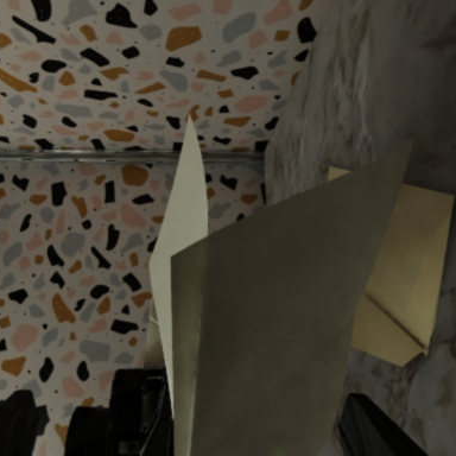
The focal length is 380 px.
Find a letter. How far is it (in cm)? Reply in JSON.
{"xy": [268, 302], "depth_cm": 12.2}
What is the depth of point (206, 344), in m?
0.107
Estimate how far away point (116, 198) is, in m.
0.914
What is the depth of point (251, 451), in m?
0.168
